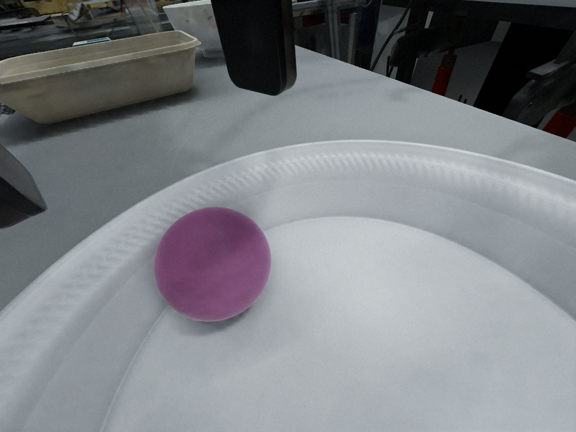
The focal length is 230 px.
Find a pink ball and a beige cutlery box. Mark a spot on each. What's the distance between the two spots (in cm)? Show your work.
Pink ball: pixel (198, 246), depth: about 6.6 cm
Beige cutlery box: pixel (66, 77), depth: about 23.1 cm
Difference in the image plane: about 24.2 cm
Depth difference = 23.1 - 6.6 = 16.5 cm
Straight-line distance = sqrt(difference in the image plane^2 + depth difference^2) = sqrt(24.2^2 + 16.5^2) = 29.3 cm
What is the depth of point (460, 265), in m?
0.096
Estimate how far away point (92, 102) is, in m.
0.260
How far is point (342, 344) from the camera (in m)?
0.080
